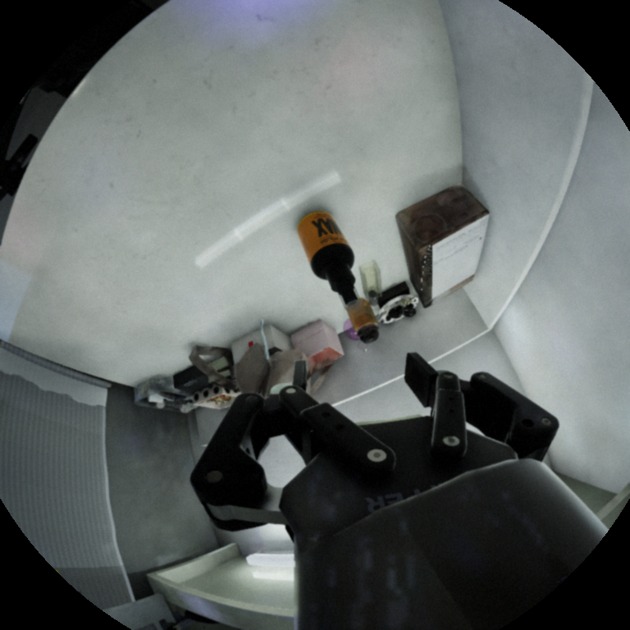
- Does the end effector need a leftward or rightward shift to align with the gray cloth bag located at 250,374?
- Left, judging by the image.
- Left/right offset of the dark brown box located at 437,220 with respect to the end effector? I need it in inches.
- For the dark brown box located at 437,220: 5.4 in to the right.
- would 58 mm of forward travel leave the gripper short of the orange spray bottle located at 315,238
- yes
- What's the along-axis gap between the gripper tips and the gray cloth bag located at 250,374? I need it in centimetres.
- About 21.6 cm along the axis.
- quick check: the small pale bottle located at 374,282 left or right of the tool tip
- The answer is right.
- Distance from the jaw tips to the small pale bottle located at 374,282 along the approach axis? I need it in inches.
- 10.1 in forward.
